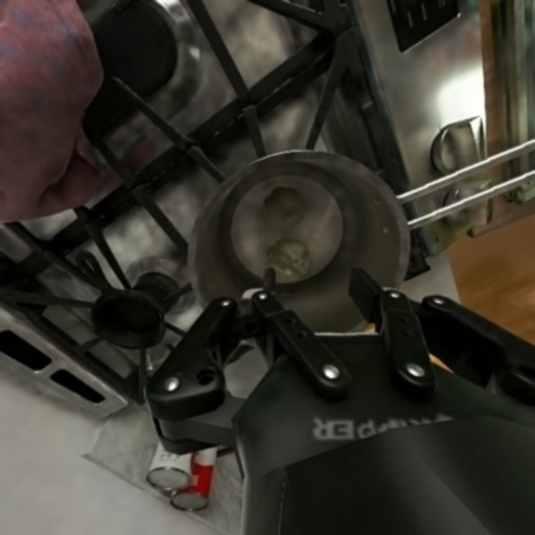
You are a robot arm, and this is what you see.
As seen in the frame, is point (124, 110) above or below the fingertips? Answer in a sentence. In the frame, point (124, 110) is above the fingertips.
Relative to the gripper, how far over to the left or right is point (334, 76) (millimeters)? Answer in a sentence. Laterally, point (334, 76) lies away from the gripper tips by 32 millimeters to the right.
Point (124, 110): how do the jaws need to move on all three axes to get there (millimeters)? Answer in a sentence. The TCP reaches point (124, 110) after a tool-frame translation of 194 millimeters to the left, 135 millimeters up and 164 millimeters forward.
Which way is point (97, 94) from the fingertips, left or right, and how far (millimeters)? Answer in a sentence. The TCP must translate sideways to align with point (97, 94), by 220 millimeters to the left.
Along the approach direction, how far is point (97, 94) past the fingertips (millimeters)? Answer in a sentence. Looking down the gripper's axis, the fingertips are behind point (97, 94) by 163 millimeters.
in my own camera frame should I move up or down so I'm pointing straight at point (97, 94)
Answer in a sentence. For the jaws to point directly at point (97, 94), the camera frame direction is up.
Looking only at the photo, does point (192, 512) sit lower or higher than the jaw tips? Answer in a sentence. In the photo, point (192, 512) appears lower than the jaw tips.
